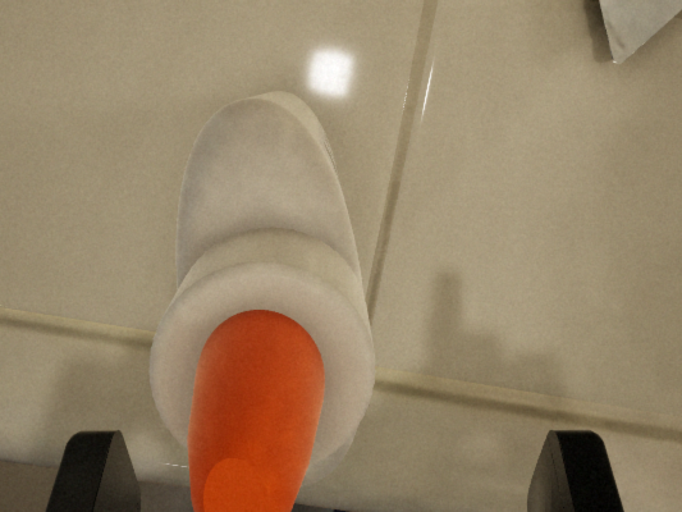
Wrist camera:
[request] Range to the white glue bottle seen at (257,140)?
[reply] 10.0 cm.
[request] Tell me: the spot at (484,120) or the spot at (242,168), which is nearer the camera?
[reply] The spot at (242,168).
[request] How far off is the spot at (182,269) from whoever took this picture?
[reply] 10.2 cm.
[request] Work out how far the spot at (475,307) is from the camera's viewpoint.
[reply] 20.8 cm.
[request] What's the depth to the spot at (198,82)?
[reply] 19.2 cm.
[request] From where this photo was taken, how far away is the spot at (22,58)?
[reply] 19.0 cm.
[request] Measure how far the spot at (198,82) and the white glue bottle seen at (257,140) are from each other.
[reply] 10.0 cm.
